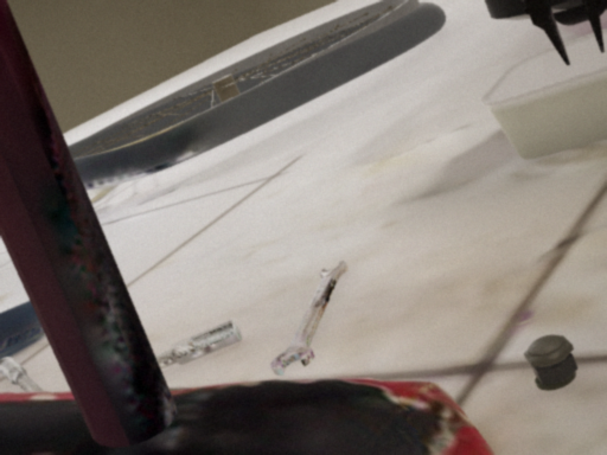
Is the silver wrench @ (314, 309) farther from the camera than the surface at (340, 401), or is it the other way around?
silver wrench @ (314, 309)
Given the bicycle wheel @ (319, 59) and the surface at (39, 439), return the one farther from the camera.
bicycle wheel @ (319, 59)
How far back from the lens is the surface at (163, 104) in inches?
72.0
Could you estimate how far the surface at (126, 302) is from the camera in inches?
11.0
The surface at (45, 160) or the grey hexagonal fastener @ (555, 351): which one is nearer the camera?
surface at (45, 160)
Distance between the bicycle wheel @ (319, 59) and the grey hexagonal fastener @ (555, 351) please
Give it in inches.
38.1
